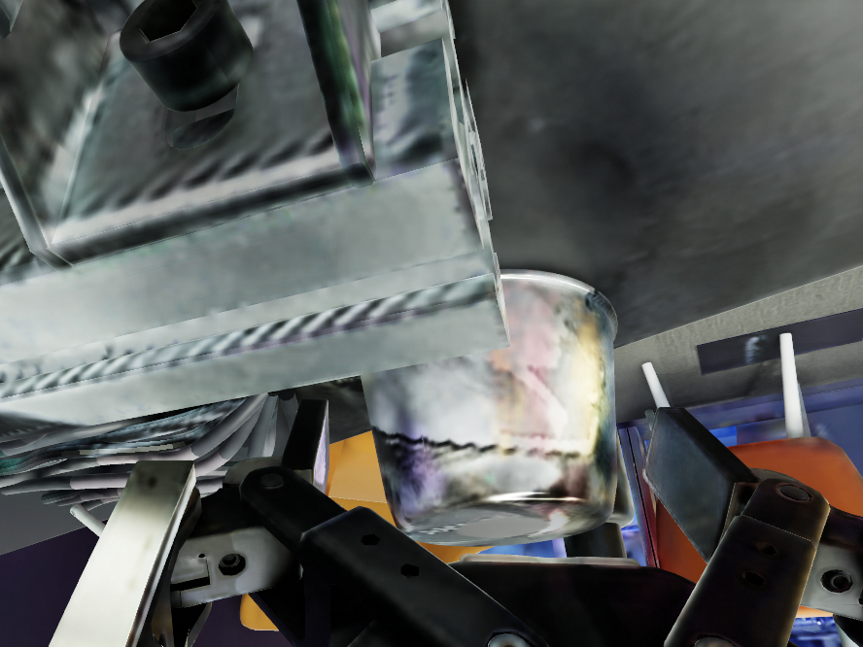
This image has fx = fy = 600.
the spot at 58,455 height off gripper centerline, wrist view: down 25mm
the spot at 348,432 offset left or right of the jaws: left 43mm
distance camera to the spot at 715,297: 167mm
finger alignment to the spot at 715,297: right 64mm and up 33mm
the spot at 348,432 distance along gripper axis: 66mm
